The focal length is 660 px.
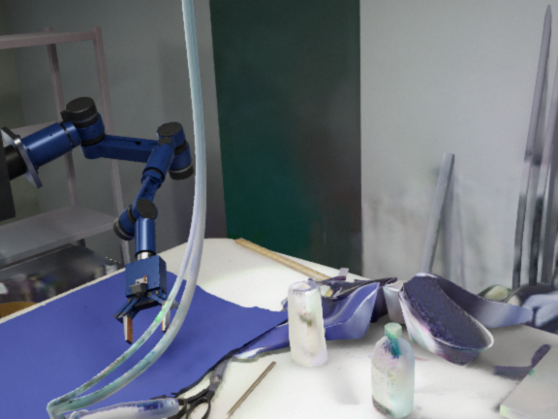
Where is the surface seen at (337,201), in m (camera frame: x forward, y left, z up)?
(3.092, -0.272, 0.038)

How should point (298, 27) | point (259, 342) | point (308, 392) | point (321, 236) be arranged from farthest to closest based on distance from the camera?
point (321, 236) > point (298, 27) > point (259, 342) > point (308, 392)

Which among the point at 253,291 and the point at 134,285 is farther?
the point at 253,291

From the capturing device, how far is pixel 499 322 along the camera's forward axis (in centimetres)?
156.6

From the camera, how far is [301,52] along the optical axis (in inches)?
117.96

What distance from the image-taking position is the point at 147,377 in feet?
4.630

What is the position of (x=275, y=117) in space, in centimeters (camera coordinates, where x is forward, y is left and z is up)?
(320.9, 1.7, 44.2)

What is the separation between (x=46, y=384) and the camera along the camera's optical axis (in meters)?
1.417

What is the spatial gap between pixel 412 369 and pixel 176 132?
3.080ft

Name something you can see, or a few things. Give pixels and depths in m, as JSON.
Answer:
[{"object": "blue fabric strip", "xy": [348, 316], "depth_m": 1.515}, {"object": "off-white upright roll", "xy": [313, 344], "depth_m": 1.428}, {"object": "thin brown stick", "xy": [248, 391], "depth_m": 1.359}, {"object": "black scissors", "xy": [213, 383], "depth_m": 1.378}, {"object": "wooden ruler", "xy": [251, 245], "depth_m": 2.102}, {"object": "translucent bottle", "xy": [394, 386], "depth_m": 1.234}]

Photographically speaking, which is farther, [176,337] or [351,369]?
[176,337]

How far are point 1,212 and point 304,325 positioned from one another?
2.999 ft

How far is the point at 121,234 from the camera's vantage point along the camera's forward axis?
62.40 inches

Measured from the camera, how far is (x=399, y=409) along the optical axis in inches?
49.28

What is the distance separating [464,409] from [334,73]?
190.1 cm

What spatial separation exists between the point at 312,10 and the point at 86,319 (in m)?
1.779

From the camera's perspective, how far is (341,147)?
9.818 feet

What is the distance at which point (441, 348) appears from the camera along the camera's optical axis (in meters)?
1.445
